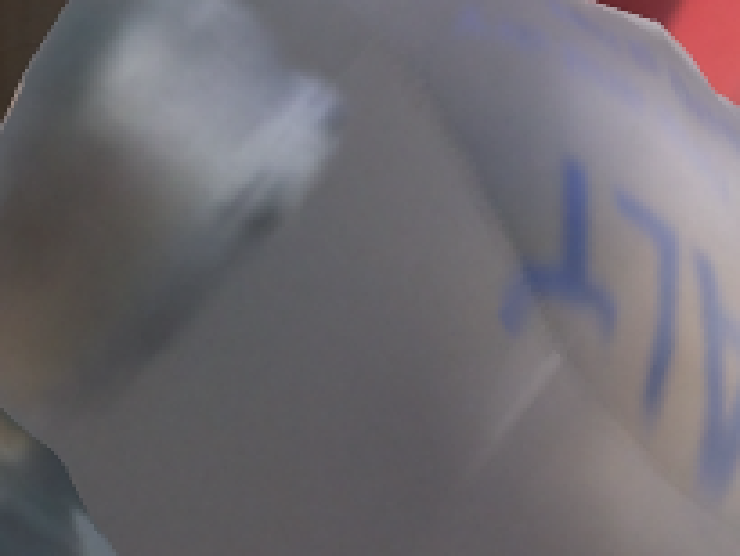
Operator: Do you think the point at (521, 366) or the point at (19, 417) is closer to the camera? Answer in a sentence.
Robot: Of the two, the point at (521, 366) and the point at (19, 417), the one nearest the camera is the point at (521, 366).
Operator: How far does the camera sit from the white salt bag at (601, 395)? Answer in a sentence.
Robot: The z-distance from the camera to the white salt bag at (601, 395) is 6.4 inches.
Operator: Find the depth of the point at (254, 290). Answer in a sentence.
Robot: Looking through the camera, the point at (254, 290) is about 6.8 inches away.
Operator: how far away is the point at (131, 409) from the camera in this shot
Answer in a sentence.
Robot: The point at (131, 409) sits 7.1 inches from the camera.
Operator: From the camera, how far is the point at (254, 370)? Answer in a sentence.
Robot: From the viewpoint of this photo, the point at (254, 370) is 6.8 inches away.
Operator: Along the viewing direction, how far away is the point at (456, 485)? Answer in a sentence.
Robot: Looking through the camera, the point at (456, 485) is about 6.4 inches away.
Operator: Estimate how far from the lens the point at (409, 149) is. Answer in a sentence.
Robot: The camera is separated from the point at (409, 149) by 6.6 inches.
Operator: Measure the straight-line distance from the white salt bag at (601, 395) to the point at (409, 149). Answer in a sentence.
Robot: The distance from the white salt bag at (601, 395) to the point at (409, 149) is 1.3 inches.
